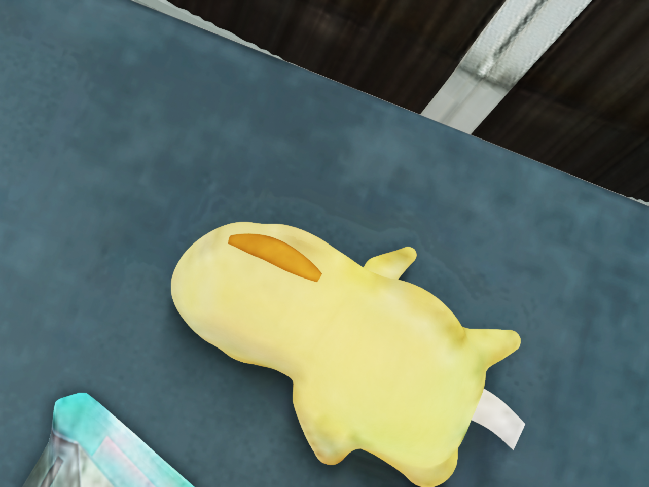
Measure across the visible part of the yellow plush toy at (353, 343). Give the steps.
True size ≈ 19.0 cm
Edge pixels: (213, 230), (465, 434)
Apparent size = sqrt((465 - 213)^2 + (434 - 230)^2) = 324 px
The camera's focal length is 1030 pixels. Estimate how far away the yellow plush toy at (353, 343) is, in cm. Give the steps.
Distance = focal length * true size / apparent size = 1030 * 19.0 / 324 = 60.4 cm
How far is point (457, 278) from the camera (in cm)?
71.8
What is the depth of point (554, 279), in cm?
73.6
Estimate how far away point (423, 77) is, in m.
1.370
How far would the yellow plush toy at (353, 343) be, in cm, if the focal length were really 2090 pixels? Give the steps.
Distance = focal length * true size / apparent size = 2090 * 19.0 / 324 = 122.6 cm
